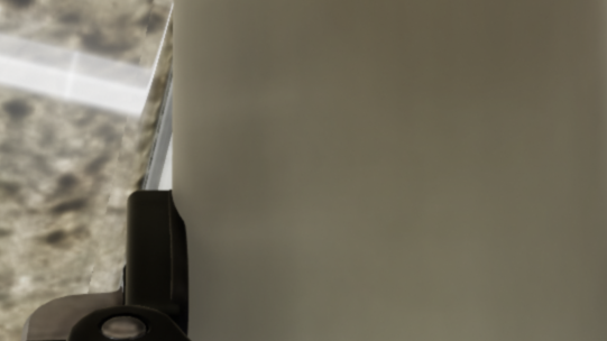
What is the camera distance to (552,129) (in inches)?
5.30

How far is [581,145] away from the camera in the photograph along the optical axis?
0.452ft

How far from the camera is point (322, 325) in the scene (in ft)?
0.42

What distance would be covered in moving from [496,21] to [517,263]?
28mm

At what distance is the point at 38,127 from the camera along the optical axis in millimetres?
285

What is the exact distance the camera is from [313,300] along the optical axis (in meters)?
0.13

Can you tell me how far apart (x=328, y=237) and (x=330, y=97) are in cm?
1.6

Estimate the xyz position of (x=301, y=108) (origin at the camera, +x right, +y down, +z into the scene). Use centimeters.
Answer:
(0.0, -0.7, 13.2)

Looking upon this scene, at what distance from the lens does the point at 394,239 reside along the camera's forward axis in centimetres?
12.9

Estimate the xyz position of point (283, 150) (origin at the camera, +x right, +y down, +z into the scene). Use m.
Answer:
(-0.002, -0.002, 0.133)

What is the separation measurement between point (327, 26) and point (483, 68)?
0.061ft

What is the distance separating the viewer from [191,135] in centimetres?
14.5

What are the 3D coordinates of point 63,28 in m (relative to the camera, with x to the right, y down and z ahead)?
(-0.059, -0.035, 0.272)

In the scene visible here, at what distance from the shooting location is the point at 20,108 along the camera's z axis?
28.2cm

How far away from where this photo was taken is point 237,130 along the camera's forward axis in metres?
0.14
